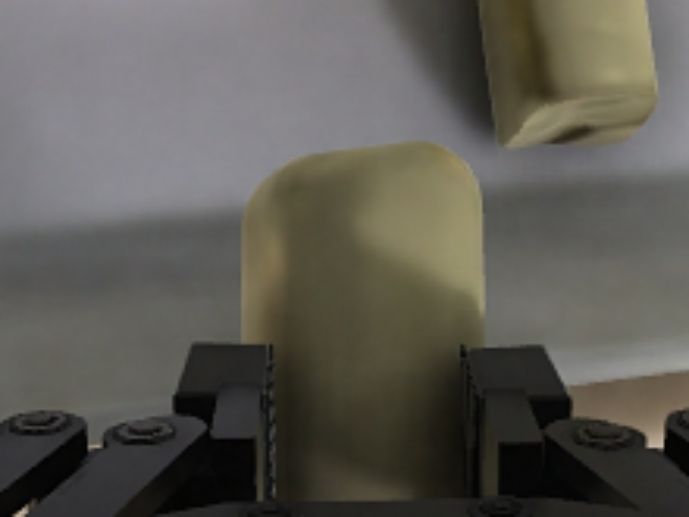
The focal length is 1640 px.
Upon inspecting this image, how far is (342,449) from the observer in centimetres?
16.4

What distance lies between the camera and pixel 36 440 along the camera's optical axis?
0.460ft

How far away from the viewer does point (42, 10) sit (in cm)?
24.6

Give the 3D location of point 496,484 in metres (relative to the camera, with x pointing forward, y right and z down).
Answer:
(0.142, 0.013, 0.020)

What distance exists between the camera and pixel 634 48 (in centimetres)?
24.9

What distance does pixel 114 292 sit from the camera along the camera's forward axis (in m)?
0.24

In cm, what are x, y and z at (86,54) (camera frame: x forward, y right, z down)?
(24.8, -3.9, -3.1)

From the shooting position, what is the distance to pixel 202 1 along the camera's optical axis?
254mm

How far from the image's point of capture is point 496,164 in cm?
26.5

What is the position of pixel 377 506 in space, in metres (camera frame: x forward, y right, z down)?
(0.118, 0.002, 0.018)

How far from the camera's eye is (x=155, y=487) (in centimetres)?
13.2

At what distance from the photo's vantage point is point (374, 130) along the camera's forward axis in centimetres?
26.0
